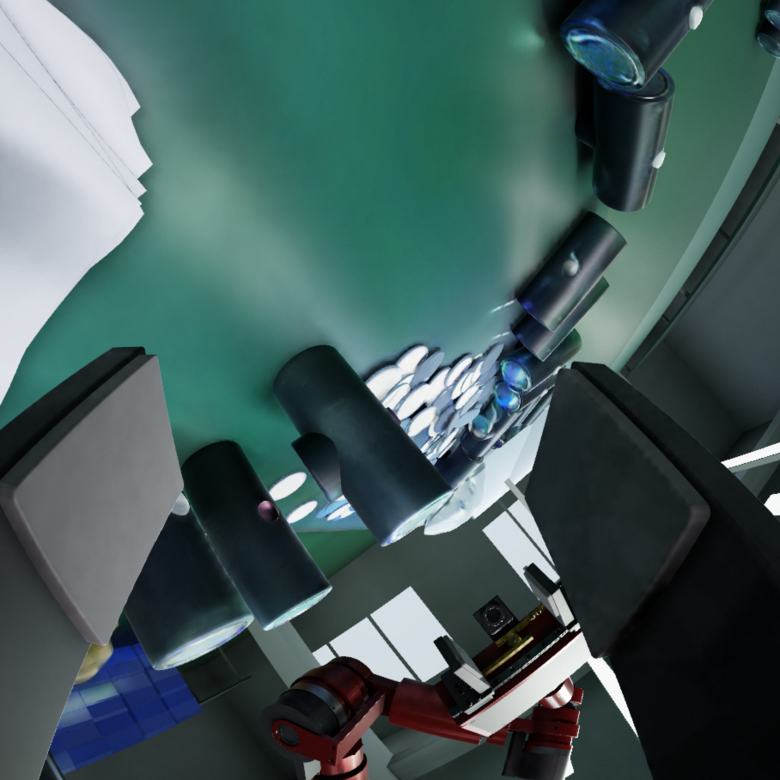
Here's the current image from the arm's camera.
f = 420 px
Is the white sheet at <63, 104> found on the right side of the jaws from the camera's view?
no
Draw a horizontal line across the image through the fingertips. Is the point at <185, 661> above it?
No.
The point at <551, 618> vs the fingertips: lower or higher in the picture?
In the picture, the point at <551, 618> appears lower than the fingertips.
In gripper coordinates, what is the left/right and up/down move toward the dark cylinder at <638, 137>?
You'd move 6.1 in right and 3.7 in up.
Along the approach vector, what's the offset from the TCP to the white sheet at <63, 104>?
1.3 in from the fingertips.
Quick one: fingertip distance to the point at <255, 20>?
Something like 4.8 in.
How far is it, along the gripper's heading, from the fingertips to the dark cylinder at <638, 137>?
Estimated 6.2 in.
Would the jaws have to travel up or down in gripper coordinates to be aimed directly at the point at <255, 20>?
Move up.
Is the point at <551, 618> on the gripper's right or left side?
For the point at <551, 618>, it's right.
